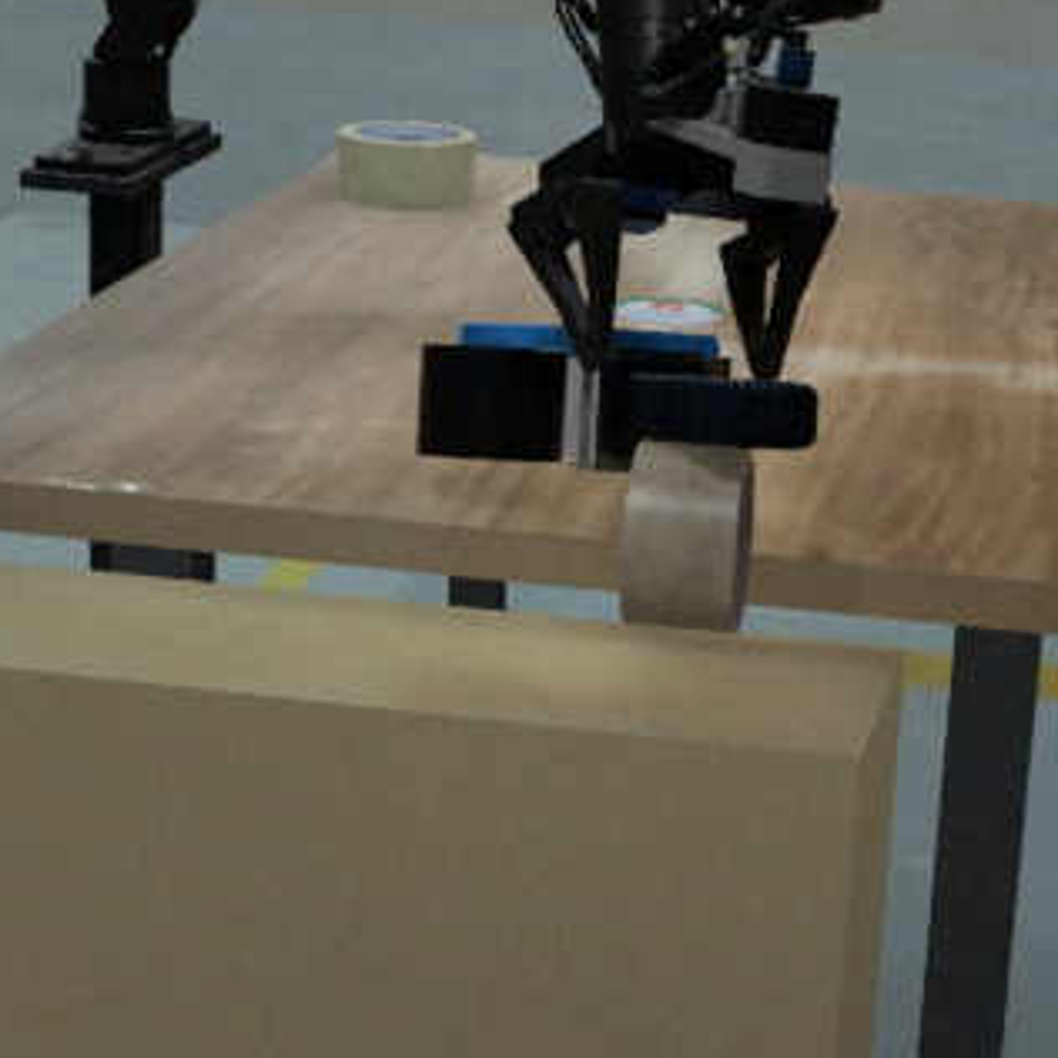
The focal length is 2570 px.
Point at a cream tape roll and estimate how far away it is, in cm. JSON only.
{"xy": [383, 159], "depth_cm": 183.3}
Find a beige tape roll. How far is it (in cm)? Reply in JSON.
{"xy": [677, 530], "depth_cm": 107.8}
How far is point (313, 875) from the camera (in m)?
1.017
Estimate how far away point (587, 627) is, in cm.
109.3
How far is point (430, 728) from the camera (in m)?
0.995
